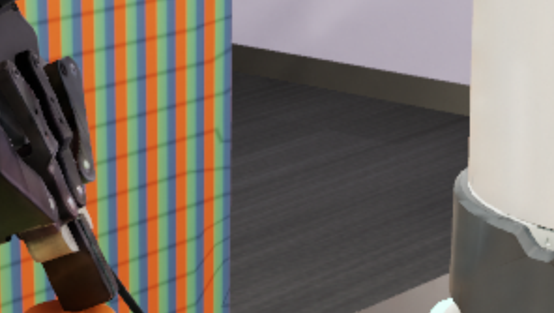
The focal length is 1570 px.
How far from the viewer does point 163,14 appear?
1449mm

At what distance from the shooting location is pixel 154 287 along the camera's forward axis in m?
1.51

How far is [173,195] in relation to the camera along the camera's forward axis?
1.51 metres

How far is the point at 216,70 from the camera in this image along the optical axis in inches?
59.80

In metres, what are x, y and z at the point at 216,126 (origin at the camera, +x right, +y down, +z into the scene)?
(-0.059, -0.029, 1.535)

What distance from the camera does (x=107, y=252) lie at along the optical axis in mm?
1456

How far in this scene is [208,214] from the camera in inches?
61.16

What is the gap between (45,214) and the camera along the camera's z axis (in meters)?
0.59

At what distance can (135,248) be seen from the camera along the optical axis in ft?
4.87

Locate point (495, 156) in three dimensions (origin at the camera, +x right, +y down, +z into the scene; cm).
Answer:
(6.0, 0.0, 44.0)

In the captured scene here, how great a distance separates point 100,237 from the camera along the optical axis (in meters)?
1.44

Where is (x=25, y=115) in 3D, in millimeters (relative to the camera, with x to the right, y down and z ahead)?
(-97, -16, 602)
